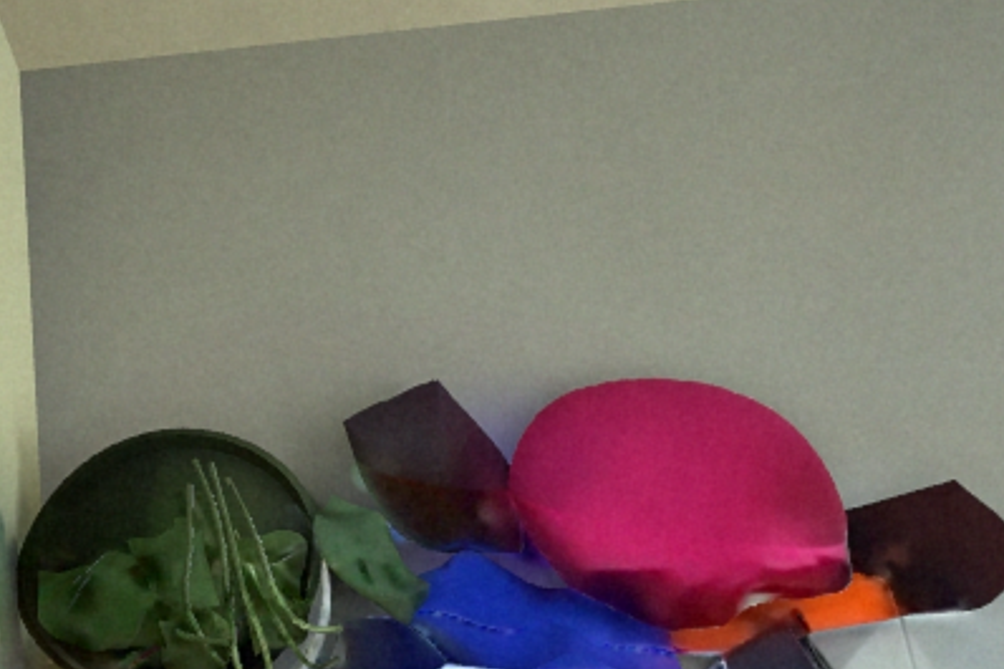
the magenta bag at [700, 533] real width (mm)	250
